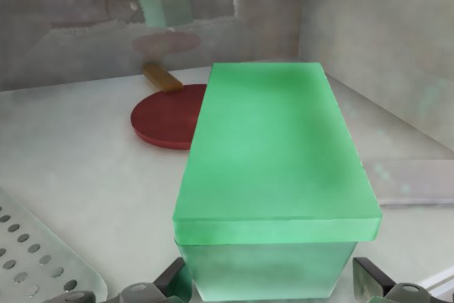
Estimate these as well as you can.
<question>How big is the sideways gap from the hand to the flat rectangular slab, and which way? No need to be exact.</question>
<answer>right 15 cm</answer>
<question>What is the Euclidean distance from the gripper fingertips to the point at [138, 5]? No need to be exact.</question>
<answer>42 cm</answer>
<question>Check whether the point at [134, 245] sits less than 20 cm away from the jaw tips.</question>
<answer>yes</answer>
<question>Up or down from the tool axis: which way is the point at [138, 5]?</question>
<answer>up</answer>
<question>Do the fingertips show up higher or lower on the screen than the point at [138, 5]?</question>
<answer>lower</answer>
